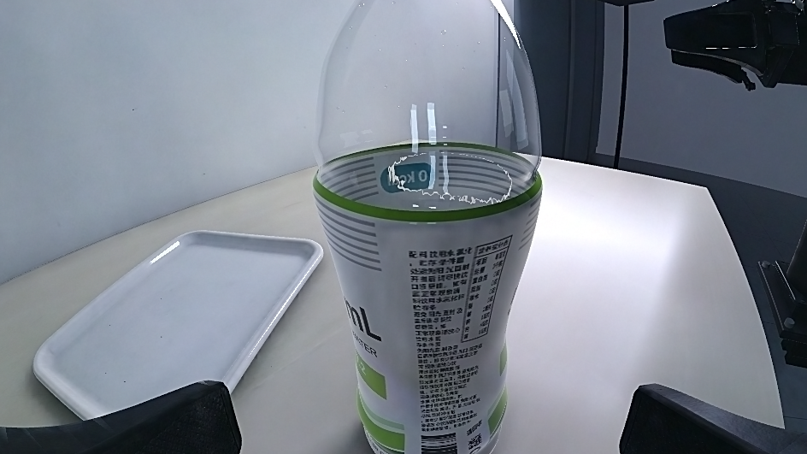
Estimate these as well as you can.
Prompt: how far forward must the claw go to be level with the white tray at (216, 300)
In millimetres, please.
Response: 176 millimetres

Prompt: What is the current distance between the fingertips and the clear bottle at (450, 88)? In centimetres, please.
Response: 7.7 centimetres

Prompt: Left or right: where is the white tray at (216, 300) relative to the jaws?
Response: left

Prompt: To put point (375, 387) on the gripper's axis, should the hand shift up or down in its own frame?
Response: down

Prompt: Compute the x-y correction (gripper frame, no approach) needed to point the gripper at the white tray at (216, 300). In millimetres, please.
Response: left by 182 millimetres, down by 41 millimetres

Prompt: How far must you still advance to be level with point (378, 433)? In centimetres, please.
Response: 5.3 centimetres

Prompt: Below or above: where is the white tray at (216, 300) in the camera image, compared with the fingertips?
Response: above

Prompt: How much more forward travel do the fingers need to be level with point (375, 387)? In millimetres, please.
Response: 47 millimetres

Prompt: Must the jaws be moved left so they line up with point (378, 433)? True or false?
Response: true

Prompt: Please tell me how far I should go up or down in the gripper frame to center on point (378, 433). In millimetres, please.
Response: down by 45 millimetres

